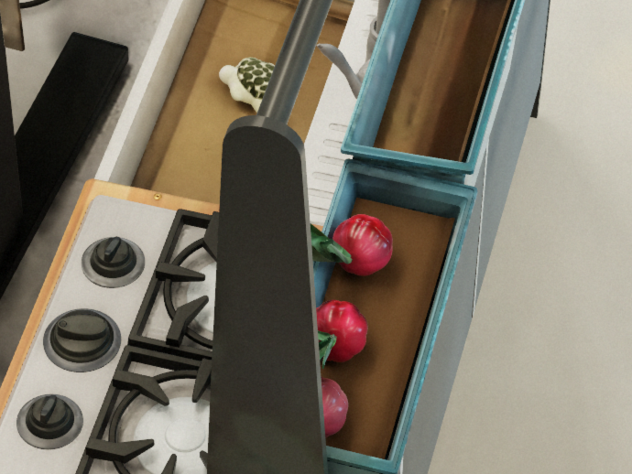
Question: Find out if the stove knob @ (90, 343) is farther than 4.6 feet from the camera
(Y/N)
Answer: Y

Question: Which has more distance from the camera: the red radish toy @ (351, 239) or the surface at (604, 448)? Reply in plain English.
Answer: The surface at (604, 448) is further away.

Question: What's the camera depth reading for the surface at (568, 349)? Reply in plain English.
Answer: That's 9.7 feet.

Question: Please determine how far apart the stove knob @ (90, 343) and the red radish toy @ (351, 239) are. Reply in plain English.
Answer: That's roughly 0.8 feet.

